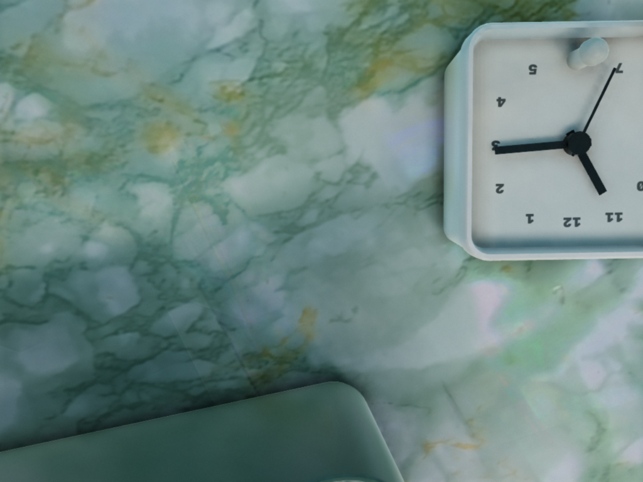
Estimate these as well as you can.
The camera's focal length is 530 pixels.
In the comparison between the point at (x=629, y=63) and the point at (x=240, y=46), the closer to the camera is the point at (x=629, y=63).
The estimated distance from the point at (x=79, y=339) to the point at (x=631, y=444) is 9.9 in.
A straight line from the point at (x=635, y=378) to the point at (x=240, y=46) would be 8.8 in long.
As the crow flies, the point at (x=366, y=206) to the point at (x=370, y=301) is 1.6 in.
The point at (x=635, y=378) lies at roughly 9.3 in from the camera.
The camera sees the point at (x=366, y=206) at a depth of 9.0 in.
The depth of the point at (x=631, y=444) is 9.4 in.
The z-distance from the camera to the point at (x=79, y=339) is 9.2 in.
